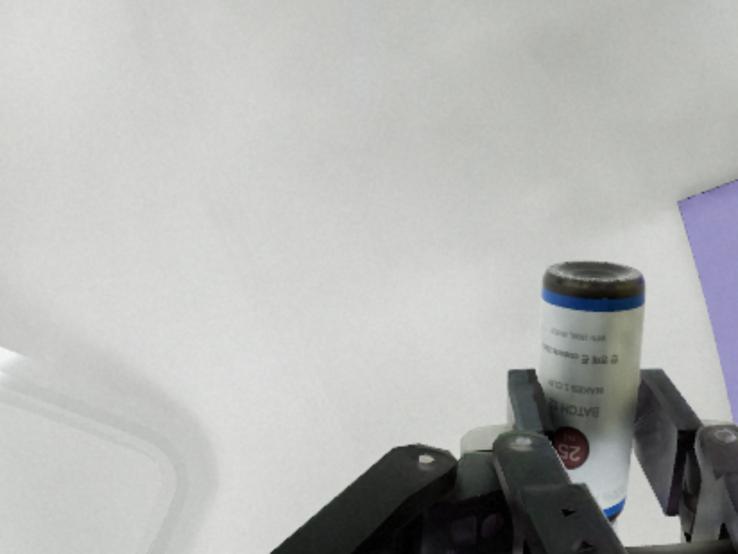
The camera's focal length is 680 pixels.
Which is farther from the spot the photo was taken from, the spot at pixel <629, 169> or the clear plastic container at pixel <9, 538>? clear plastic container at pixel <9, 538>
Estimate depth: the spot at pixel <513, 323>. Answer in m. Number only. 0.260
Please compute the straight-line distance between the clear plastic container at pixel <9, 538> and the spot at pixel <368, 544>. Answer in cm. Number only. 26.1
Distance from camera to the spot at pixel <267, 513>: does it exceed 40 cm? Nope.
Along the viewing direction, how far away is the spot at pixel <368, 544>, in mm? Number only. 97
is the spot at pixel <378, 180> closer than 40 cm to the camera Yep.
